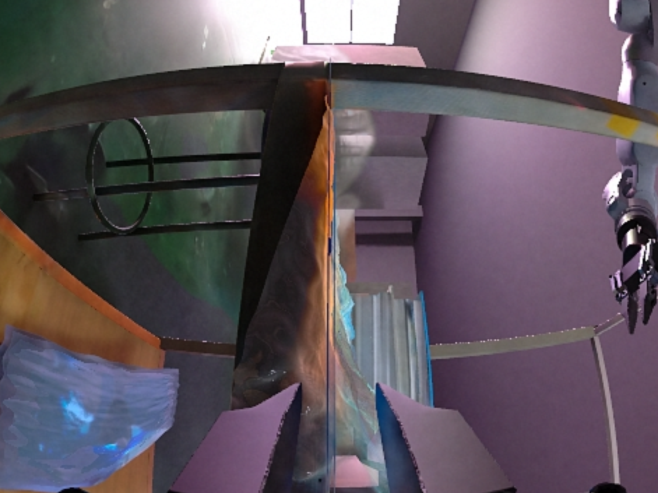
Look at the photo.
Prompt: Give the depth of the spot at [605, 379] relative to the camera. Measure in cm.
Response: Approximately 100.0 cm

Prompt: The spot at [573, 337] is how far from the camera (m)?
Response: Approximately 1.090 m

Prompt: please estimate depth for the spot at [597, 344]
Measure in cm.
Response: Approximately 107.5 cm

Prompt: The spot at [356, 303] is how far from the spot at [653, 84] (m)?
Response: Approximately 0.608 m

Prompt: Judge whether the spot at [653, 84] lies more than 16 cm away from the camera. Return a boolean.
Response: True

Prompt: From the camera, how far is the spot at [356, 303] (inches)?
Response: Approximately 20.5 in

